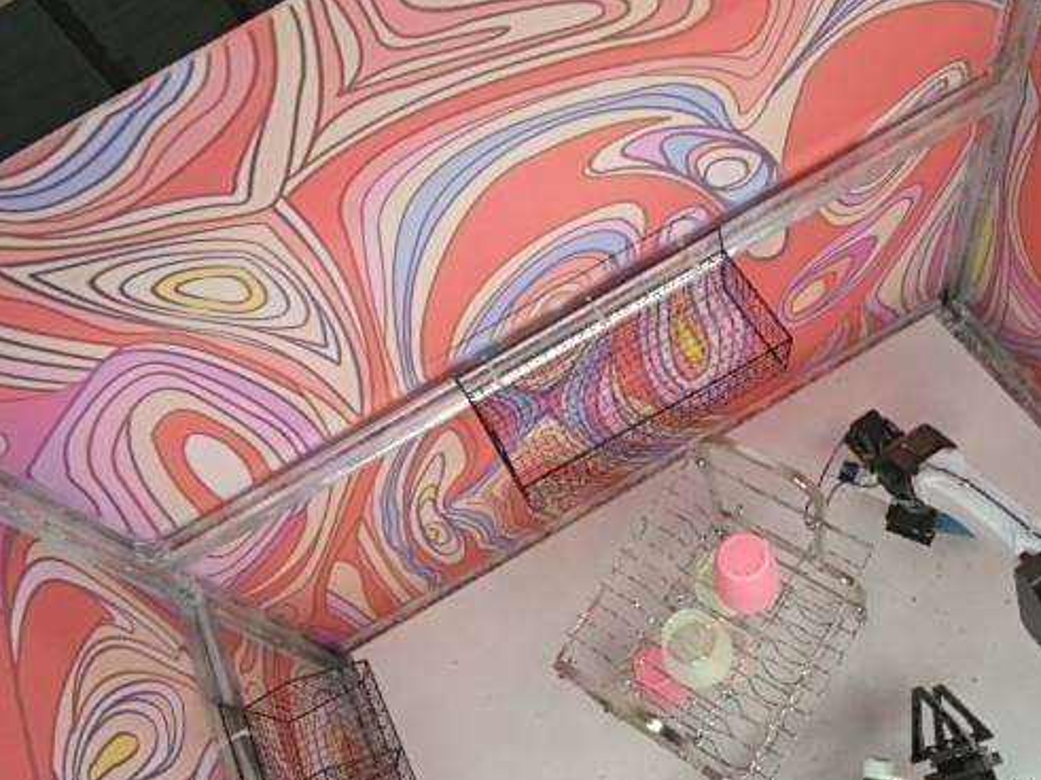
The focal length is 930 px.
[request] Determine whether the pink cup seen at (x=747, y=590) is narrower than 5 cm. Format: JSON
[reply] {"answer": false}
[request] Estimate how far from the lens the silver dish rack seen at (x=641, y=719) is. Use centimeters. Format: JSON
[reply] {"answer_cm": 94.9}
